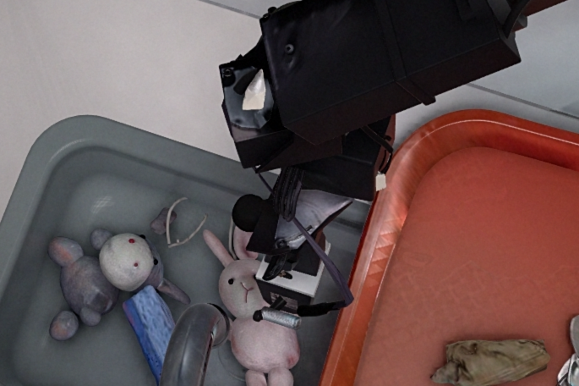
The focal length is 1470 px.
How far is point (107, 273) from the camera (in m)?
0.87
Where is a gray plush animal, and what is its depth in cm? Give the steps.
Location: (84, 296)
Endpoints: (60, 285), (162, 261)
Apparent span = √((162 − 60)² + (285 − 261)²) = 105 px
Actual span ≈ 6.5 cm
Distance from the camera = focal length × actual span / apparent span = 1470 × 6.5 / 105 = 91.0 cm
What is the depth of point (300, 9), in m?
0.57
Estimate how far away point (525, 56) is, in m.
0.86
